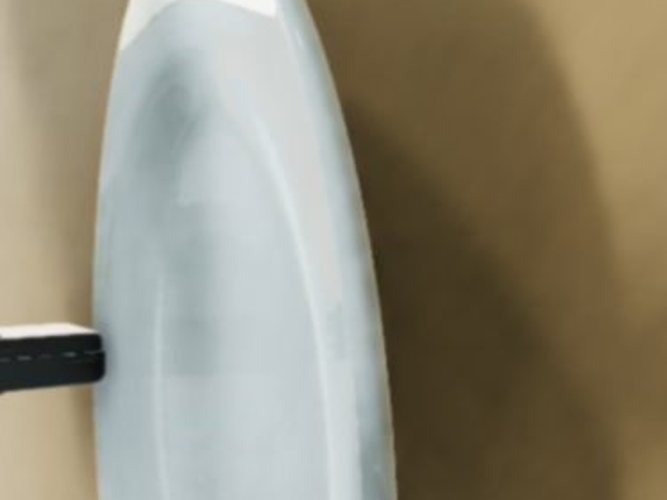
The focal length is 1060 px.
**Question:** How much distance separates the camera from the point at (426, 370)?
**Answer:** About 13.8 cm.

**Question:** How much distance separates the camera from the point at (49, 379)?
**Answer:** About 21.4 cm.

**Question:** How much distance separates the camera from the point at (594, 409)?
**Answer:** About 11.3 cm.

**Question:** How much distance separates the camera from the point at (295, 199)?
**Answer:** About 11.4 cm.

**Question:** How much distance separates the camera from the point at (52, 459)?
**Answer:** About 27.2 cm.

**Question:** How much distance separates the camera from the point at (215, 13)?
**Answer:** About 14.1 cm.

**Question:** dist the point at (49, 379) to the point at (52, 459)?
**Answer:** About 6.5 cm.

